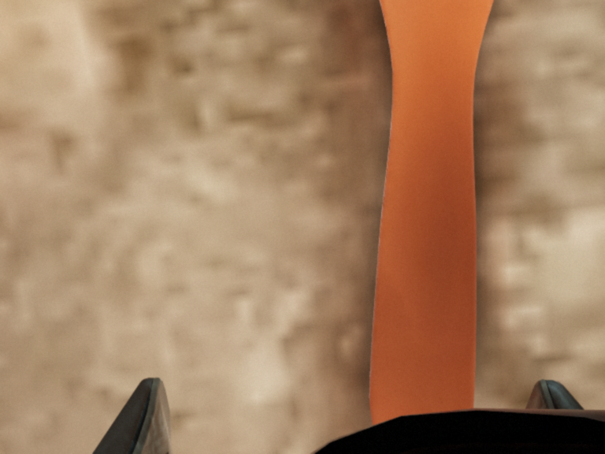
Query: How far does the orange spoon at pixel x=434, y=280 sit from the surface at x=541, y=407?
Result: about 4 cm
Query: Tell me if the orange spoon at pixel x=434, y=280 is nearer to the camera than 7.6 cm.
Result: no
Query: does the surface at x=541, y=407 sit closer to the lens than the surface at x=383, y=223 does
Result: yes
